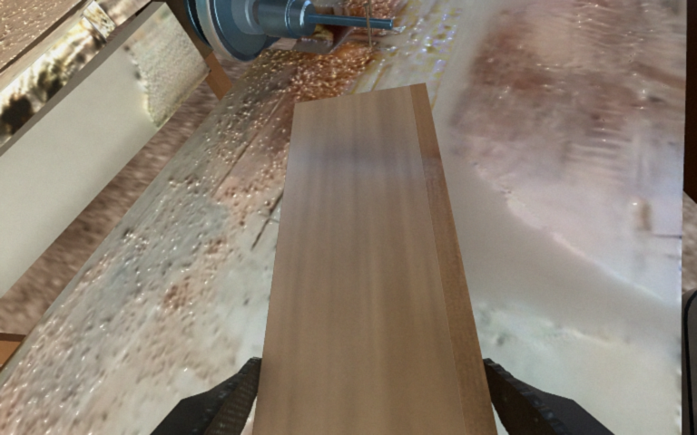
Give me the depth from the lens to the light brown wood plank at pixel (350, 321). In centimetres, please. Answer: 11.2 centimetres
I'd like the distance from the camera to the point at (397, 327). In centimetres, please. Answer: 10.8 centimetres
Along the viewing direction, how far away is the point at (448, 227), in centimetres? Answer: 12.3 centimetres
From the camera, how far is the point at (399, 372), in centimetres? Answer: 10.1 centimetres
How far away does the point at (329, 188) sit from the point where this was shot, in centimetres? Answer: 14.4 centimetres
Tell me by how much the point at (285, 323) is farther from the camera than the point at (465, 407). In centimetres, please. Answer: 2.3 centimetres
